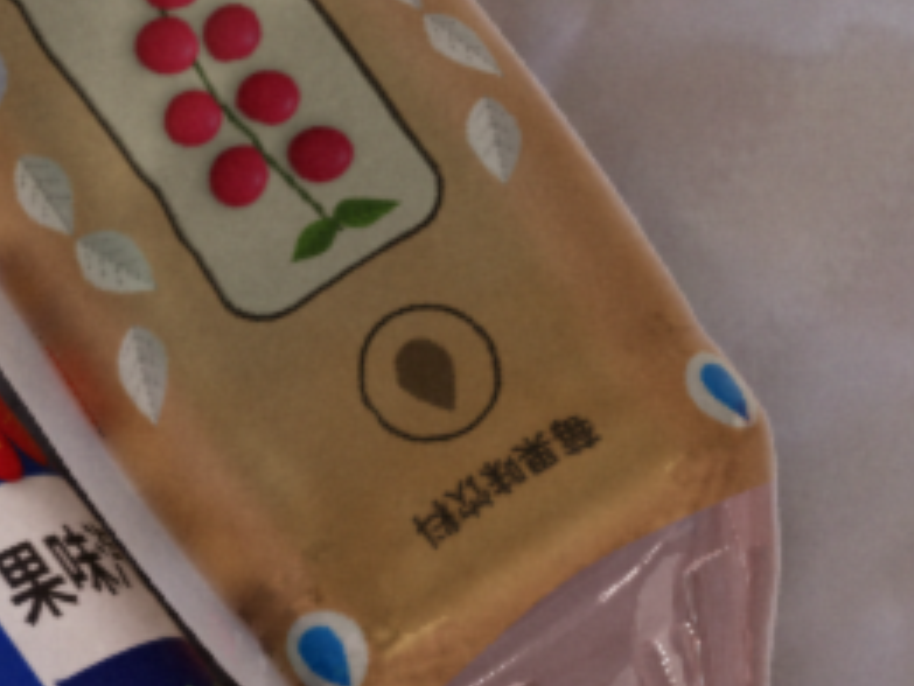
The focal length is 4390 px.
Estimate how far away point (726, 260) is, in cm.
52.0
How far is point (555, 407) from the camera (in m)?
0.456
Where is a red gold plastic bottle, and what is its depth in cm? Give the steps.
Pixel: (243, 187)
Edge pixels: (24, 400), (510, 47)
Span in pixels = sqrt((510 - 24)^2 + (400 - 47)^2) = 601 px
Real span ≈ 6.8 cm
Distance from the camera = focal length * real span / span in pixels = 4390 * 6.8 / 601 = 49.7 cm
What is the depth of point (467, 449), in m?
0.455
